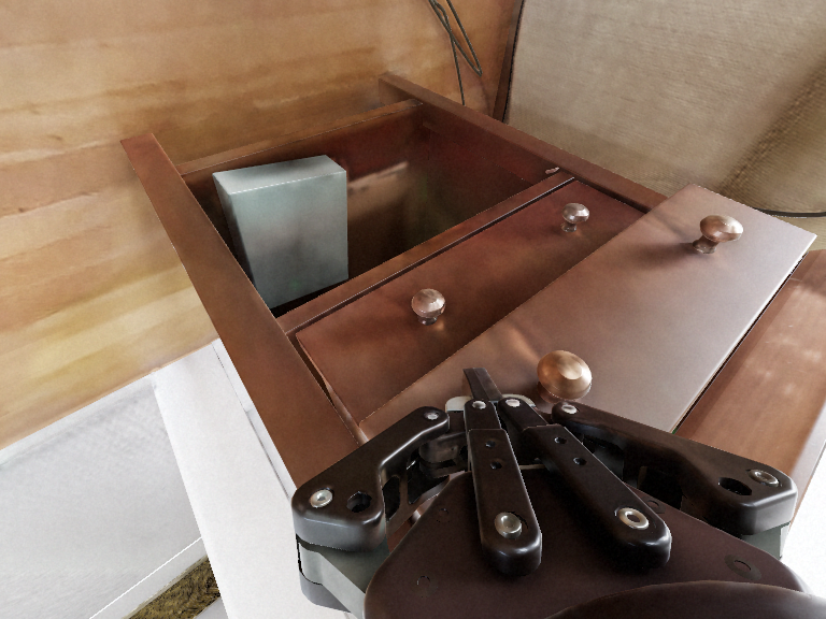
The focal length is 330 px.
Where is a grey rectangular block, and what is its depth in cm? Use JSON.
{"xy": [272, 228], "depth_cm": 43.8}
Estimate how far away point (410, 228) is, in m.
0.71
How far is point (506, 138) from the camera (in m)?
0.45
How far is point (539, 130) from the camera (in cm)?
74.2
